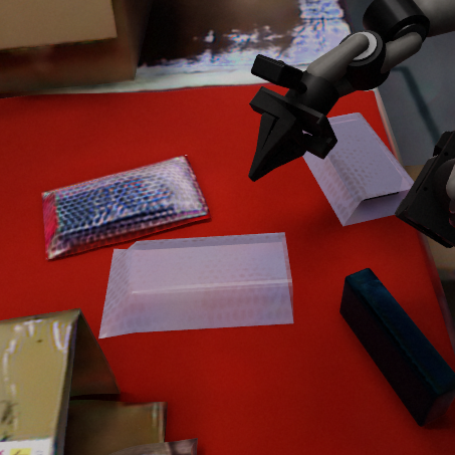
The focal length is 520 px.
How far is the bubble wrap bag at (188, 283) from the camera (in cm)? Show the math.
True size ≈ 23.5 cm
Endpoints: (106, 290), (291, 276)
Size in the image = √((291 − 106)² + (290 − 276)²) = 186 px
Distance from the camera = focal length × true size / size in the image = 520 × 23.5 / 186 = 65.7 cm
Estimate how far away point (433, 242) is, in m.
1.322
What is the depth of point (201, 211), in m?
0.761
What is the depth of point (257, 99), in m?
0.633
